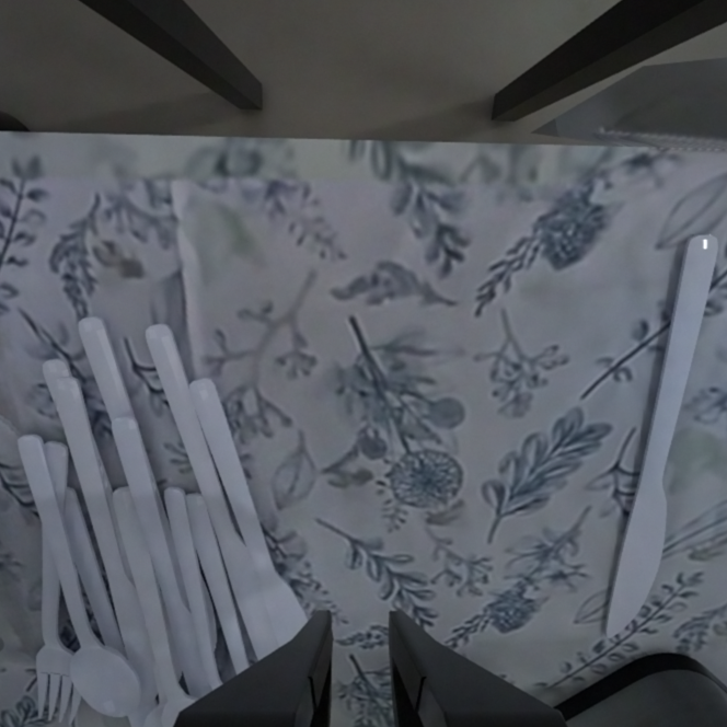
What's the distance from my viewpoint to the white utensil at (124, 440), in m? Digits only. 0.168
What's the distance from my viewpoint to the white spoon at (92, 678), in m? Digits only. 0.221
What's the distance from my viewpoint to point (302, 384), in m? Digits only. 0.169
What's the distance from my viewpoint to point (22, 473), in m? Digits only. 0.185
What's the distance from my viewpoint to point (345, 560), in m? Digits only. 0.201
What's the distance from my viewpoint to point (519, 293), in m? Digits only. 0.155
